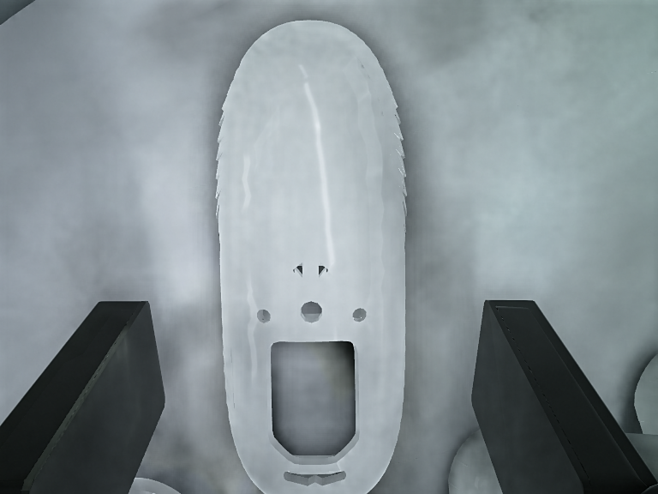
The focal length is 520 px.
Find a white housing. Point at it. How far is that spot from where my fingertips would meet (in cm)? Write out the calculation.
Where the fingertips would meet: pixel (317, 334), depth ≈ 9.3 cm
White housing: pixel (284, 141), depth ≈ 8.6 cm
Forward = object depth − fingertip depth = 8.6 − 9.3 = -0.7 cm
Right of the fingertips ≈ -0.5 cm
Down from the fingertips ≈ -3.3 cm
Straight-line distance = √(forward² + right² + down²) = √((-0.7)² + (-0.5)² + (-3.3)²) = 3.4 cm
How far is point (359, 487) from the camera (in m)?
0.10
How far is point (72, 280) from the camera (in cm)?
10.2
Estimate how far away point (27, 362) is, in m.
0.11
